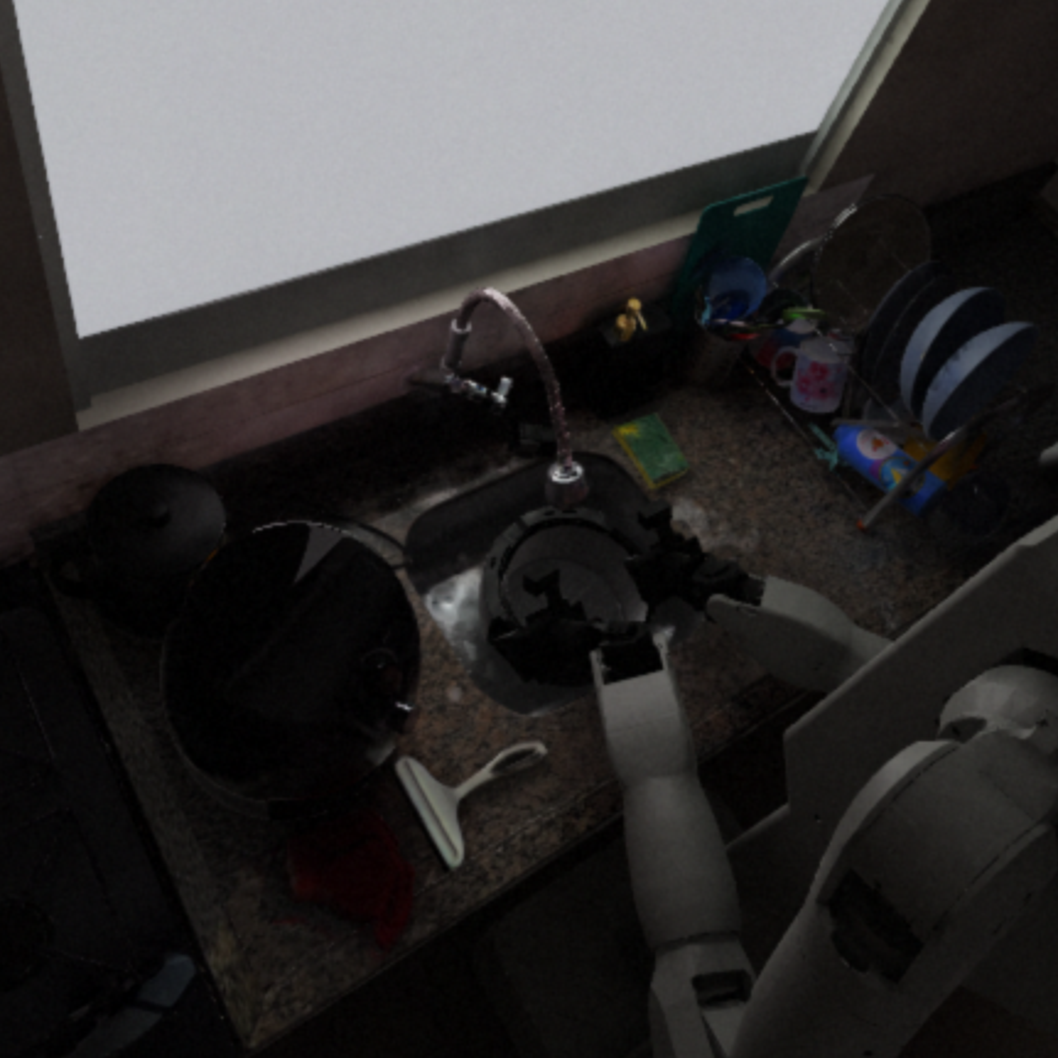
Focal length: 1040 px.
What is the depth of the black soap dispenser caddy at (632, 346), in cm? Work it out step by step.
Actual span ≈ 18.8 cm
Edges: (602, 419), (651, 304)
Apparent span = √((651 - 602)² + (419 - 304)²) = 125 px
Depth = focal length × actual span / apparent span = 1040 × 18.8 / 125 = 156.4 cm
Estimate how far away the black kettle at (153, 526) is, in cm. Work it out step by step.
Actual span ≈ 19.2 cm
Edges: (98, 611), (191, 470)
Apparent span = √((191 - 98)² + (611 - 470)²) = 169 px
Depth = focal length × actual span / apparent span = 1040 × 19.2 / 169 = 118.2 cm
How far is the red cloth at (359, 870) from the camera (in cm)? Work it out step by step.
Actual span ≈ 14.8 cm
Edges: (292, 834), (412, 898)
Apparent span = √((412 - 292)² + (898 - 834)²) = 136 px
Depth = focal length × actual span / apparent span = 1040 × 14.8 / 136 = 113.2 cm
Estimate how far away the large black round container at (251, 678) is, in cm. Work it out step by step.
Actual span ≈ 25.2 cm
Edges: (159, 670), (422, 670)
Apparent span = 422 - 159 = 263 px
Depth = focal length × actual span / apparent span = 1040 × 25.2 / 263 = 99.7 cm
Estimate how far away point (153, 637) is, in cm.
119.2
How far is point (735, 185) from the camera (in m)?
1.55
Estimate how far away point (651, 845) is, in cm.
107.5
